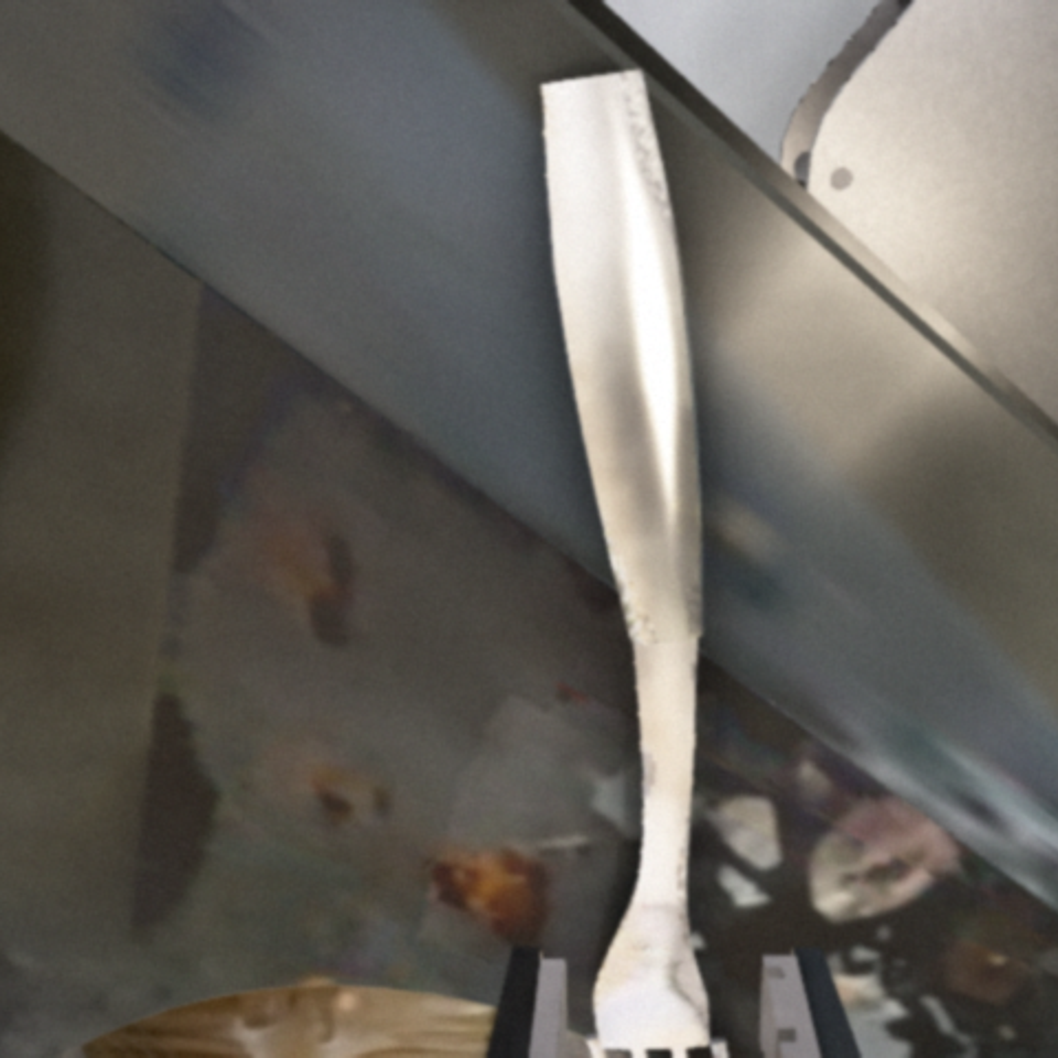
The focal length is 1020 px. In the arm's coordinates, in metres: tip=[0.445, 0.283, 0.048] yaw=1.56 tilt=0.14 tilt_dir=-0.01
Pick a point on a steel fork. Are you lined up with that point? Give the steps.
Steel fork: pixel (602, 184)
Where the gripper would land: (658, 823)
Gap right in the picture ≈ -0.008 m
Gap up in the picture ≈ 0.093 m
Picture right, in the arm's axes = (cos(yaw), sin(yaw)) = (cos(1.56), sin(1.56)) = (0.011, 1.000)
Picture up, in the arm's axes = (-sin(yaw), cos(yaw)) = (-1.000, 0.011)
Move = gap right * picture right + gap up * picture up = -0.008 * (0.011, 1.000) + 0.093 * (-1.000, 0.011) = (-0.093, -0.007) m
Goal = tip + move = (0.445, 0.283) + (-0.093, -0.007) = (0.352, 0.276) m
Distance to move = sqrt((-0.093)^2 + (-0.007)^2) = 0.093 m
Lined up (within 0.02 m)? 0.093 >= 0.02, so no
